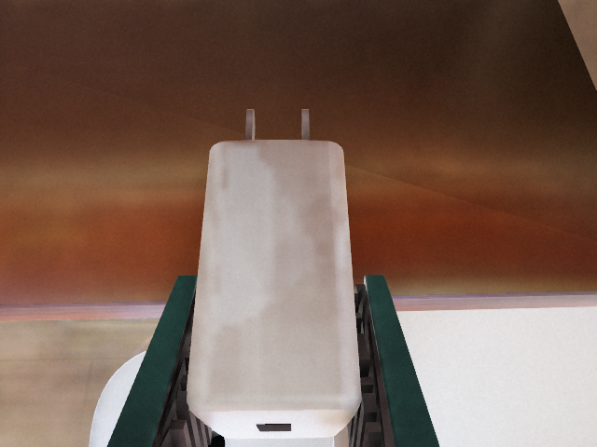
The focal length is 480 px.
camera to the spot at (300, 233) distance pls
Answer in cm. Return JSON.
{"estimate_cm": 8.5}

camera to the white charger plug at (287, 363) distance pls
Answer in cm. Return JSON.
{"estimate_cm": 7.4}

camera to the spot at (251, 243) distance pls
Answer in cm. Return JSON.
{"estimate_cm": 8.4}

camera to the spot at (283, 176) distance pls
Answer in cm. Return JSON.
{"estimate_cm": 9.1}

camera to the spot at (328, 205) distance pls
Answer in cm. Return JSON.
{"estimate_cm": 8.9}

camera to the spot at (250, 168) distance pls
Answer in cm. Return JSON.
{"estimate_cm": 9.2}

